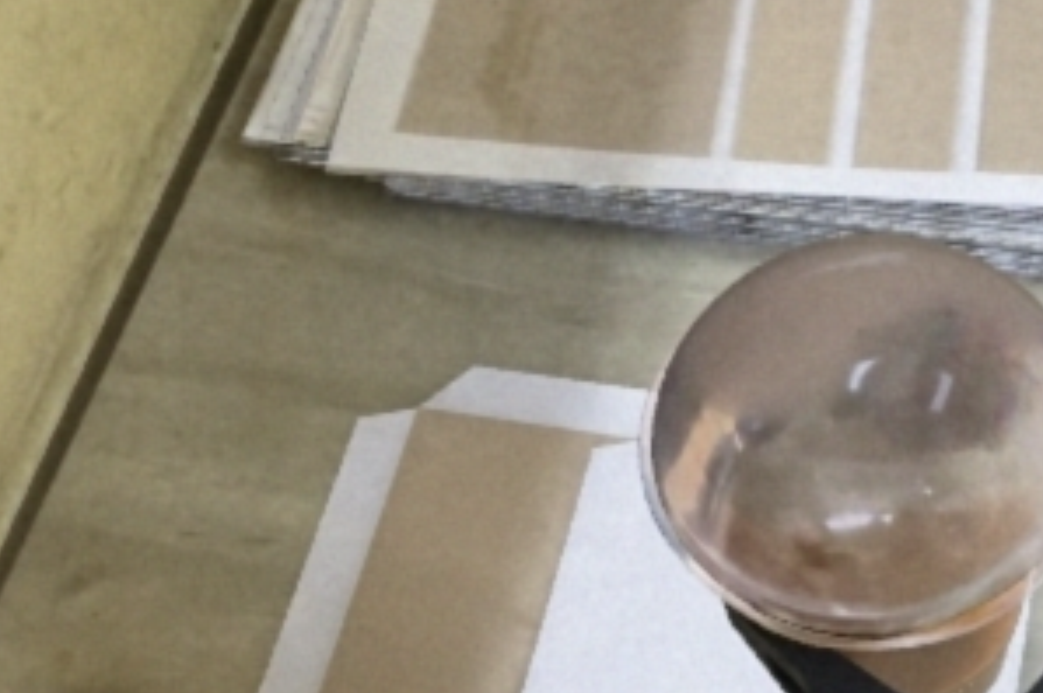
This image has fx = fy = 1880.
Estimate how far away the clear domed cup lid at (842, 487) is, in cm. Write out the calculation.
Actual size ~ 8.0 cm
Endpoints: (755, 618), (990, 266)
Size in pixels = sqrt((990 - 755)**2 + (618 - 266)**2) = 423 px
Depth = focal length * actual size / size in pixels = 1880 * 8.0 / 423 = 35.6 cm
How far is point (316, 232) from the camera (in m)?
0.811
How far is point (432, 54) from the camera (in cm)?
77.9
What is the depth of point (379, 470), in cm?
74.6
